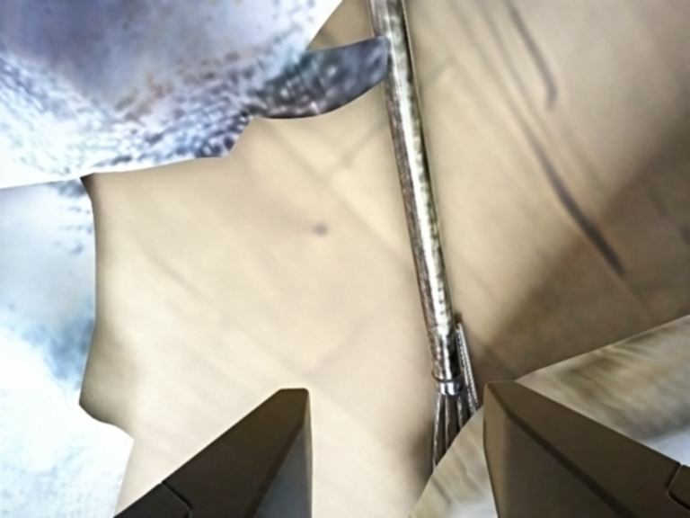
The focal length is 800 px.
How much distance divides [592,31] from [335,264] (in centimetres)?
6.8

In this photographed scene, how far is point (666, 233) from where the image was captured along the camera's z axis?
0.605ft

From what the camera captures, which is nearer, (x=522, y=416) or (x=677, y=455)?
(x=522, y=416)

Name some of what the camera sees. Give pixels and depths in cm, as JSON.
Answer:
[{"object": "metal whisk", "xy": [391, 17], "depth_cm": 13.6}]

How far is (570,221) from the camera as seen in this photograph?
175mm

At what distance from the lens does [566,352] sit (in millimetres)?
192

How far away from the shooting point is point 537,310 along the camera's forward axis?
0.603ft

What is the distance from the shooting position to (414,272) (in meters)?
0.169

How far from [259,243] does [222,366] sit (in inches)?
1.13

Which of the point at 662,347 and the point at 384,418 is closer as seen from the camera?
the point at 662,347

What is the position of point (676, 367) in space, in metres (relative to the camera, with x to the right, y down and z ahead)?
(0.060, 0.019, 0.144)

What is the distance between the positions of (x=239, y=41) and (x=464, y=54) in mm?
56

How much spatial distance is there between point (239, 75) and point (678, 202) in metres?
0.115

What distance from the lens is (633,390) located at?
148 millimetres

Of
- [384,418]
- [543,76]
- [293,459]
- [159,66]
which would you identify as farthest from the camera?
[384,418]

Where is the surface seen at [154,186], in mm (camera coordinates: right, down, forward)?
(-34, -13, 145)

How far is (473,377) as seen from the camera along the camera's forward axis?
182 mm

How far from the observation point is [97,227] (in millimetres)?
145
